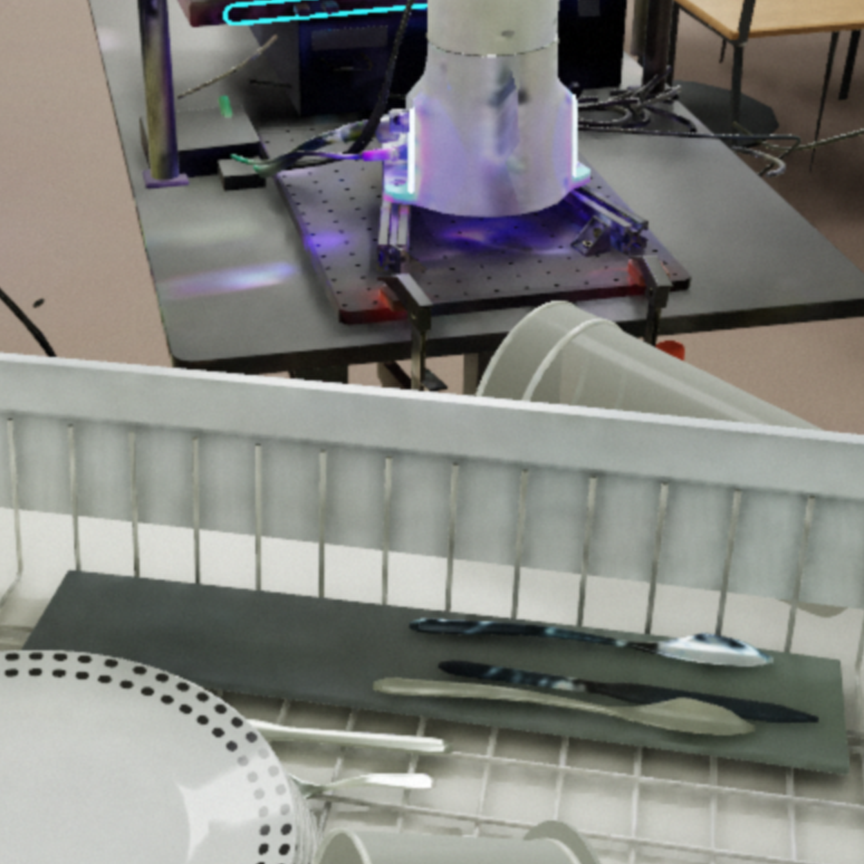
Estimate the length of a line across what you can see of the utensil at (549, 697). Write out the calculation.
Real size ≈ 17.7 cm
Endpoints: (385, 677), (749, 723)
Apparent size = √((749 − 385)² + (723 − 677)²) = 367 px
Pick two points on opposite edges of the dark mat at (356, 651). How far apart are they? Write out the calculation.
Real size ≈ 41.4 cm
Endpoints: (45, 609), (845, 717)
Apparent size = √((845 − 45)² + (717 − 609)²) = 807 px
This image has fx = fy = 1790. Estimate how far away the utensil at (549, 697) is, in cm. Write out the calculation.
Distance from the camera = focal length × real size ÷ apparent size = 1790 × 17.7 ÷ 367 = 86.3 cm
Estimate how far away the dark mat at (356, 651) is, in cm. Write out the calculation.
Distance from the camera = focal length × real size ÷ apparent size = 1790 × 41.4 ÷ 807 = 91.8 cm
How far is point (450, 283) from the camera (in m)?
1.528
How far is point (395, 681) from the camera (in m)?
0.909
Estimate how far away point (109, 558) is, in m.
1.048
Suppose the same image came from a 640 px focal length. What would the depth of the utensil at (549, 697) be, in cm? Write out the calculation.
Distance from the camera = focal length × real size ÷ apparent size = 640 × 17.7 ÷ 367 = 30.9 cm
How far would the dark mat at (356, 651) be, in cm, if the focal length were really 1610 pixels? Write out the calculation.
Distance from the camera = focal length × real size ÷ apparent size = 1610 × 41.4 ÷ 807 = 82.6 cm
